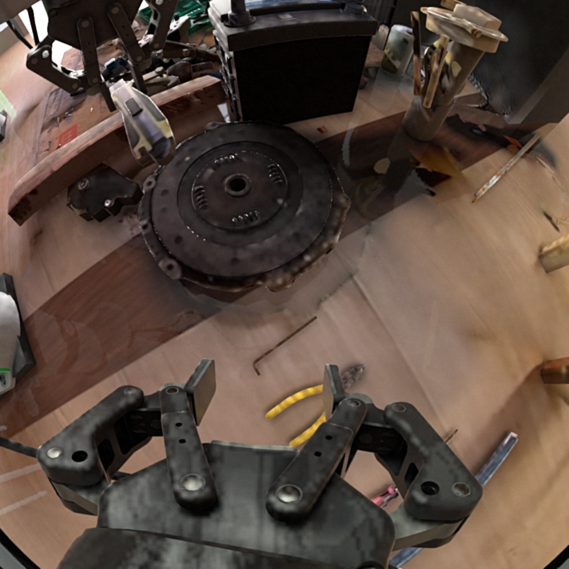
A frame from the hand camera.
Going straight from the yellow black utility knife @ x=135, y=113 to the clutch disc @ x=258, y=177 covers 16 centimeters.
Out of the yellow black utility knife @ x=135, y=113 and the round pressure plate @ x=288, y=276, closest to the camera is the yellow black utility knife.
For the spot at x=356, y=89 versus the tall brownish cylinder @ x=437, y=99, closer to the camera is the tall brownish cylinder @ x=437, y=99.
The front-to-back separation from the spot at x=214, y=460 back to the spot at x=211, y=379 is 7 centimeters.
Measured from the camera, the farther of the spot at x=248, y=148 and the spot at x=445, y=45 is the spot at x=248, y=148.
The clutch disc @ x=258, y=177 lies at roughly 32 centimeters from the camera.
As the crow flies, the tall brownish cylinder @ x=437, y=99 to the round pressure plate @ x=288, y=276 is 34 centimeters.
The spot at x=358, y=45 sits 27 centimeters from the camera.
